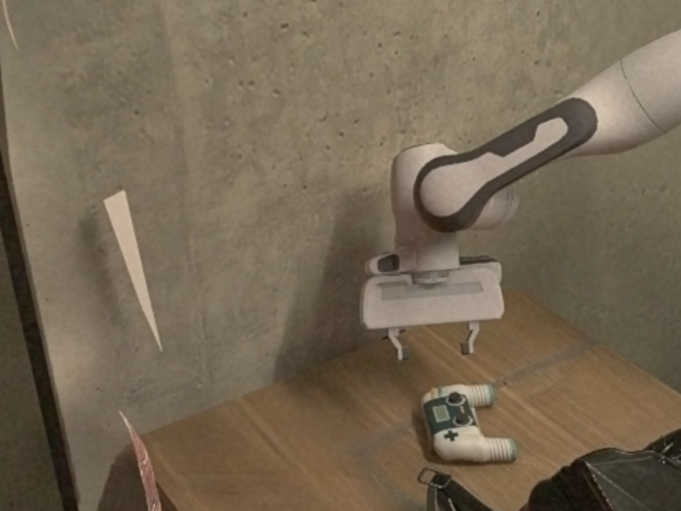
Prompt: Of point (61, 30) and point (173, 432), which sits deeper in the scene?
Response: point (173, 432)

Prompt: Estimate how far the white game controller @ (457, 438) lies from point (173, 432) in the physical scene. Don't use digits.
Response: forty-three centimetres

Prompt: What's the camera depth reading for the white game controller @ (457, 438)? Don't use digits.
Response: one hundred seventy centimetres

